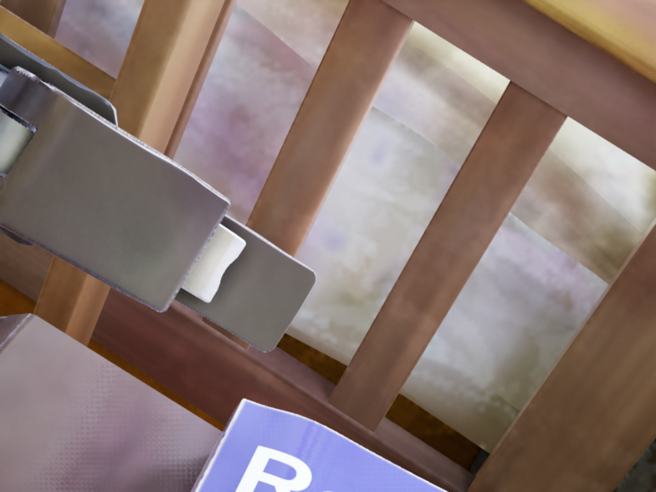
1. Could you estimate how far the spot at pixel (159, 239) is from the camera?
35.8 centimetres
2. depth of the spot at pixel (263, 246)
40.6 centimetres
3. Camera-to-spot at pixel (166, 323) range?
124.0 centimetres
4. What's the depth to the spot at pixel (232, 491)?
46.1 centimetres
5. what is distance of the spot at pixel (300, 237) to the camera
114.3 centimetres
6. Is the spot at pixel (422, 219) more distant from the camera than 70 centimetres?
yes
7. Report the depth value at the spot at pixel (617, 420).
110.5 centimetres
